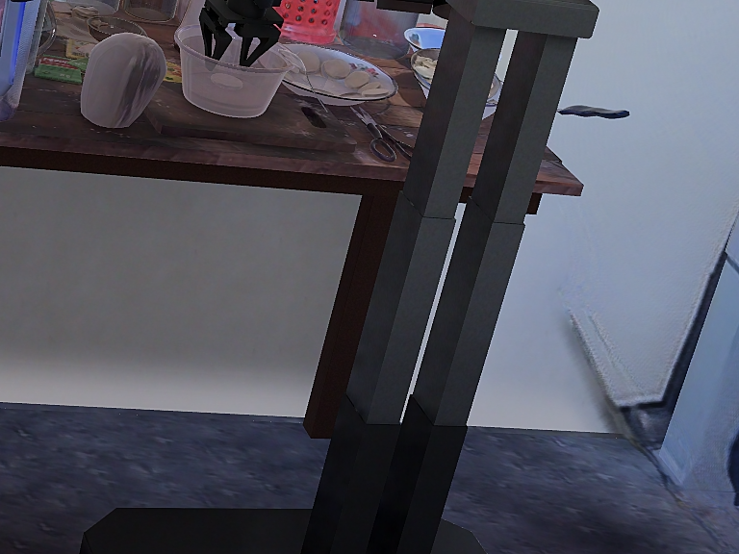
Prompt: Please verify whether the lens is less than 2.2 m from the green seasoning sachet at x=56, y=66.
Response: no

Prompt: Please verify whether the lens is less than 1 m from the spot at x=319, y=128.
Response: no

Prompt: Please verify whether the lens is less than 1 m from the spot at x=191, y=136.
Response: no

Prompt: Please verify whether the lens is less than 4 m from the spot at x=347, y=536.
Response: yes

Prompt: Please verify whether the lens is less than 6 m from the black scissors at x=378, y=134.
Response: yes

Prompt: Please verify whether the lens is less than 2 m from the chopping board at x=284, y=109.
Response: no

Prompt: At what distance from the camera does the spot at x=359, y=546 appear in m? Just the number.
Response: 2.50

